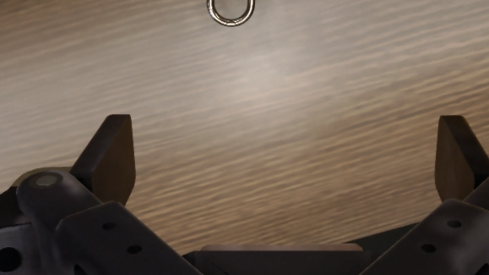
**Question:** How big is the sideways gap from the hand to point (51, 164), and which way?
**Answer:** 0.131 m left

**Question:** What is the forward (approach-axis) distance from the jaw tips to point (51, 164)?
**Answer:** Roughly 0.149 m

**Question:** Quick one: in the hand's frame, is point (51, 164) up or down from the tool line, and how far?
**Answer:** 0.088 m down

